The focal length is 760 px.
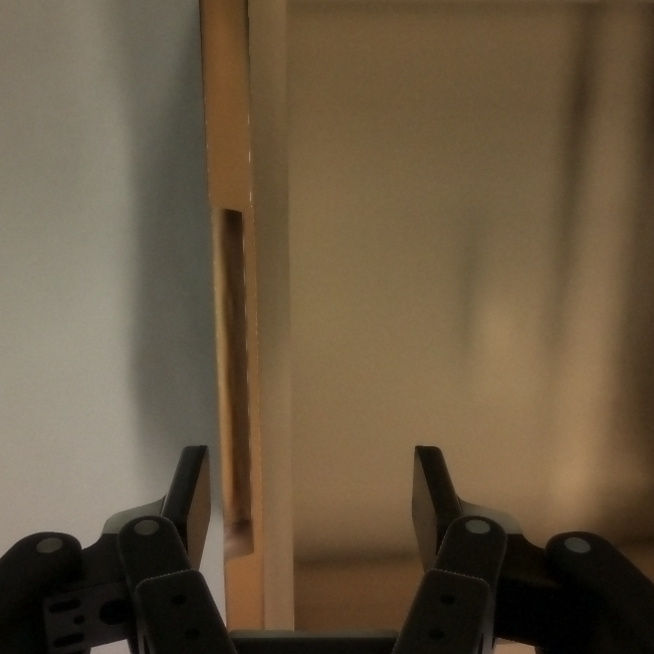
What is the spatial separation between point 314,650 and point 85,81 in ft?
1.037

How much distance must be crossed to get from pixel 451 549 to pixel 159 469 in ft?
1.013

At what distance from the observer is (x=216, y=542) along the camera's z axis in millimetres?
450

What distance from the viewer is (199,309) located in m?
0.406

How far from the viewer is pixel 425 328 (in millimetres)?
352

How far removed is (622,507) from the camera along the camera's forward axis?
39.4 cm

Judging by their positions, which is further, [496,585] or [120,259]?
[120,259]

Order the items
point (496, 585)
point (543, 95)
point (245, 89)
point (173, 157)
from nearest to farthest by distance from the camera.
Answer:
point (496, 585) → point (245, 89) → point (543, 95) → point (173, 157)

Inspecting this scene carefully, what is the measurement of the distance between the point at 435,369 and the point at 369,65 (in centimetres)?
14.0

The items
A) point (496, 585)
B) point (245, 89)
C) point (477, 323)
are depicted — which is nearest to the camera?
point (496, 585)

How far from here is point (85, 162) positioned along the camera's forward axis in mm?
376

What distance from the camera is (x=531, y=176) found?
1.102 ft

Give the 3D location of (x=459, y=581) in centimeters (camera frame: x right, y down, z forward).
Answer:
(2.3, 4.4, 13.4)

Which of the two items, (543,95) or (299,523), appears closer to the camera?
(543,95)

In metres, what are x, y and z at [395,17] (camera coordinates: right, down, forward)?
(0.028, -0.126, 0.309)

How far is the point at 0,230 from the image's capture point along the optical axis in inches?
15.03

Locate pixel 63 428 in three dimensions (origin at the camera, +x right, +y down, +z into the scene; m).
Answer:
(-0.145, 0.056, 0.418)

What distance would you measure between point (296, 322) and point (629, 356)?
6.32 inches

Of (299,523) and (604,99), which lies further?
(299,523)

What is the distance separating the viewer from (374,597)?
357 mm

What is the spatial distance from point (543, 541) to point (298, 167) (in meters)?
0.228

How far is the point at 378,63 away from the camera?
12.37 inches

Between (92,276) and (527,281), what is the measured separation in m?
0.218
